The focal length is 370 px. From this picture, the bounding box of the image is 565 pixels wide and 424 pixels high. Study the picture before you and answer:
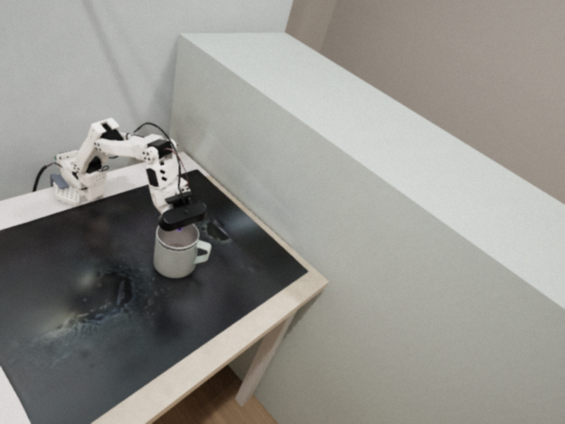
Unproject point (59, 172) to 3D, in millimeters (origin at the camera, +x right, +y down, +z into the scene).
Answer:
(-592, -105, 988)

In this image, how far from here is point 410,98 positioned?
2.189 metres

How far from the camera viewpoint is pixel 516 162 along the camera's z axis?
1.929 m

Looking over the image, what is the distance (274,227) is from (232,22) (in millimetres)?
614

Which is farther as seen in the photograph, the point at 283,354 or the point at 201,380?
the point at 283,354

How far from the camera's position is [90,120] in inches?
37.68

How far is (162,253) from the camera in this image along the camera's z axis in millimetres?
757

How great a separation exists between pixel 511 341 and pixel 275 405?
0.907m

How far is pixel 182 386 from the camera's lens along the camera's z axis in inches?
25.42

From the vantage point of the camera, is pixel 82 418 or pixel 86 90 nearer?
pixel 82 418

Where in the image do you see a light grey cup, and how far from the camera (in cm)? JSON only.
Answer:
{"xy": [175, 245], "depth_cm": 85.0}

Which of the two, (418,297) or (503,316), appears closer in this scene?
(503,316)

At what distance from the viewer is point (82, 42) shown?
82.7 centimetres

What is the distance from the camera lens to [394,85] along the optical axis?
2.226 meters

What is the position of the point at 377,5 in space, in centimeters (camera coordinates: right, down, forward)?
(54.5, -119.0, 214.1)

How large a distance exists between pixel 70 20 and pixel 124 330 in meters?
0.650

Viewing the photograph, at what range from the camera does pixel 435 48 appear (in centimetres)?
201.0

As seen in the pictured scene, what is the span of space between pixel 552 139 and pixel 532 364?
1.556 m
